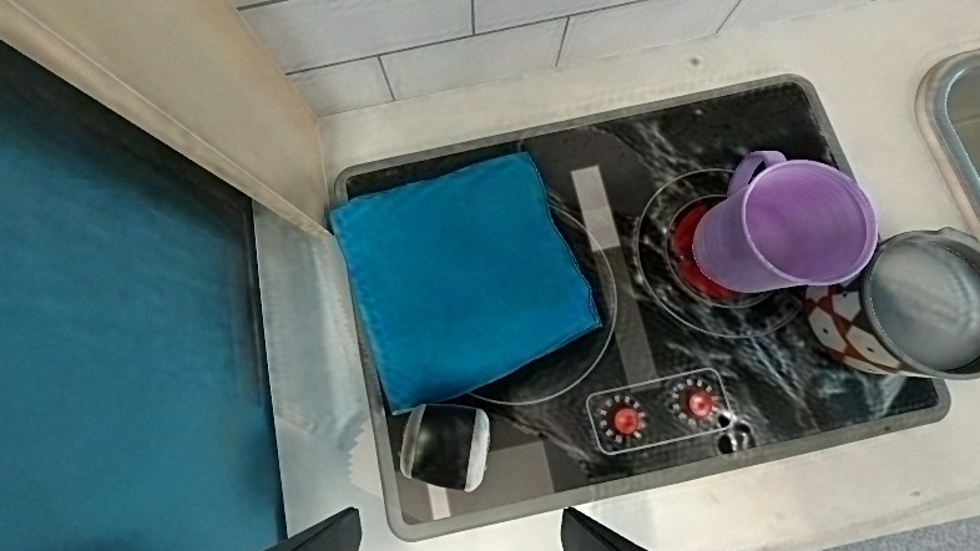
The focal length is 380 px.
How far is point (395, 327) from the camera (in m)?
0.187
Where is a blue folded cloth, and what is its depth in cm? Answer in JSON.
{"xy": [443, 303], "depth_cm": 18.7}
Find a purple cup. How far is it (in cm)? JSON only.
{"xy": [821, 242], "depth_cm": 16.5}
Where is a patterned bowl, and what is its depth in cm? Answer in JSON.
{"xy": [848, 334], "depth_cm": 16.9}
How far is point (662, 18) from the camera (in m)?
0.204
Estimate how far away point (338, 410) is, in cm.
19.2
